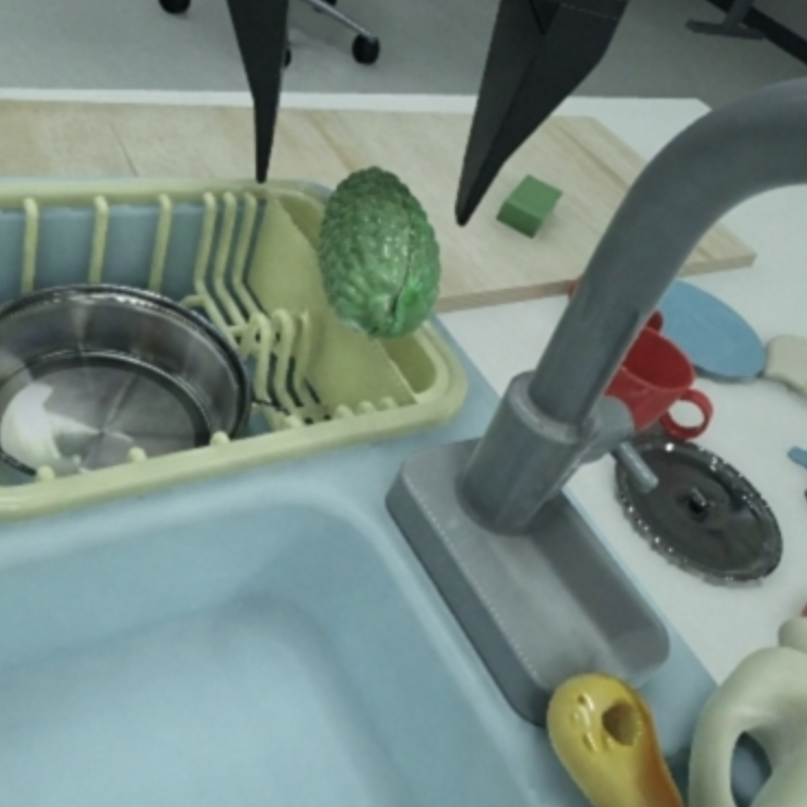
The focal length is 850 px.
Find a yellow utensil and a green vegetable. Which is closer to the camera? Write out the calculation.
Yellow utensil: at (604, 768), depth ≈ 19.4 cm
Green vegetable: at (381, 263), depth ≈ 27.8 cm
Compare the depths: 19.4 < 27.8
Answer: yellow utensil
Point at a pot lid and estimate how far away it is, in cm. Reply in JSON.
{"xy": [687, 510], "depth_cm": 45.3}
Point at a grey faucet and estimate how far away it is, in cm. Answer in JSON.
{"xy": [554, 633], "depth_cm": 22.4}
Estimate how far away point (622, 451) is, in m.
0.24
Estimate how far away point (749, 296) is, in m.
0.67
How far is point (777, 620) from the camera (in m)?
0.42
